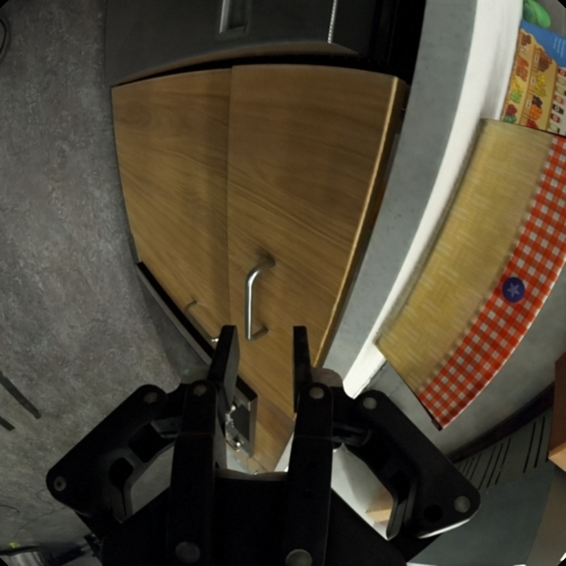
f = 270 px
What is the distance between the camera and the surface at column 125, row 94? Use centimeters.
41.1 centimetres

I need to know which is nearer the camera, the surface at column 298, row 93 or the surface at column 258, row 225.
the surface at column 298, row 93

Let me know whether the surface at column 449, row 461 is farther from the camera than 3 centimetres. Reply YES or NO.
YES

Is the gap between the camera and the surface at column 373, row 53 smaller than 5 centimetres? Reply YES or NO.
NO

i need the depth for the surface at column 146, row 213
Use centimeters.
56.0 centimetres

